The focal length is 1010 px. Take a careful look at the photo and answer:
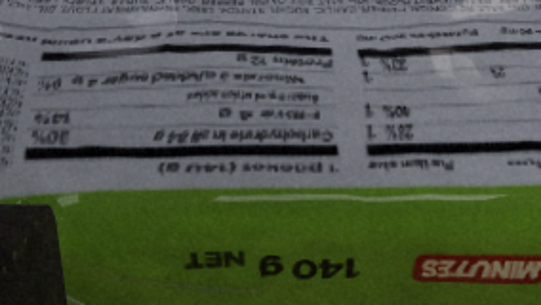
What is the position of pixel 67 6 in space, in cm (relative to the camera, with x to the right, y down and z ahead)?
(-3.3, -2.4, 17.3)

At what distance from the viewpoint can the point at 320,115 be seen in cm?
15.7

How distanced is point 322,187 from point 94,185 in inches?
1.34

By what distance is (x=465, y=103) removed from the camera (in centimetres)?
15.7

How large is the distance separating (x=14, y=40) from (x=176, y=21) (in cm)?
2.6

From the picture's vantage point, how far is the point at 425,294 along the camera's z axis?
0.162m

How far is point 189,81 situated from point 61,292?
3.53 inches

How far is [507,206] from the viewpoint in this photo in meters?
0.150

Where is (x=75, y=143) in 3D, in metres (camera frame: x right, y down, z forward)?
(-0.029, -0.001, 0.156)

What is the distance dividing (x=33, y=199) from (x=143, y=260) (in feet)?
0.061

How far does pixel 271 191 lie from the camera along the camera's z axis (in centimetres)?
15.2

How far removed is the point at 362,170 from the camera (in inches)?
6.00

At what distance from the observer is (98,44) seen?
0.167 metres

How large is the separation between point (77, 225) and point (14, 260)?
91 millimetres

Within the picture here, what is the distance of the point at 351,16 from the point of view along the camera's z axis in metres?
0.170

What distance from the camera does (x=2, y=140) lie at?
6.23 inches

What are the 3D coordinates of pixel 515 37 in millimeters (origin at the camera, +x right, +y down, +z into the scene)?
(40, -19, 165)
